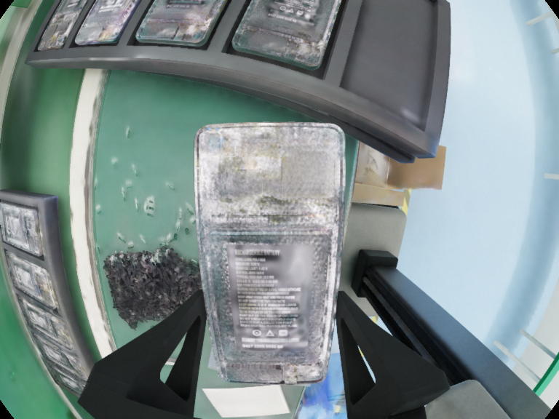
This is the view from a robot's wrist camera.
How much further from the camera does the surface at <258, 413> appear to be than the surface at <78, 39>? Measure in inches. Return JSON. -> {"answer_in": 6.3}
Is the phone near <247, 254> at a shallower depth than the dark grey tray near <385, 77>? Return JSON. -> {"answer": true}
Where along the depth axis is the surface at <250, 288>, counting from the camera? Measure in inches. Return JSON. -> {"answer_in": 4.6}
How far is the surface at <288, 407> from me, looking through this camera? Measure in inches. Return JSON. -> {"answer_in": 11.5}
Which is further off, the surface at <321, 72> or the surface at <99, 367>? Return JSON. -> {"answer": "surface at <321, 72>"}
Please report the distance between the lens and the surface at <440, 23>. Measure in inches. Return JSON. -> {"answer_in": 5.8}
I'd like to know the distance between the surface at <258, 413> and the dark grey tray near <385, 77>. Measure in inches. Return JSON. -> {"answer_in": 19.9}
